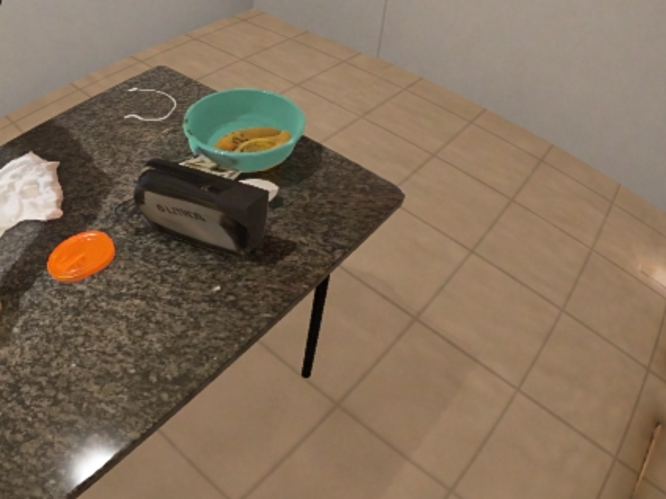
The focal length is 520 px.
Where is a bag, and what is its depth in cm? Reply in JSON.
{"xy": [234, 207], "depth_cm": 83.9}
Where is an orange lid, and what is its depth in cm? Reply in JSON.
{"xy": [95, 248], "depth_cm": 92.3}
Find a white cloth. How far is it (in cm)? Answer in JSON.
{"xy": [32, 195], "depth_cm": 101.1}
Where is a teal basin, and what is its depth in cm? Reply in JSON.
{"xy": [219, 107], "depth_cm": 118.7}
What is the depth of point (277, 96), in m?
1.146
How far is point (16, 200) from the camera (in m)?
1.006
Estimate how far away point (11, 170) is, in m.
1.081
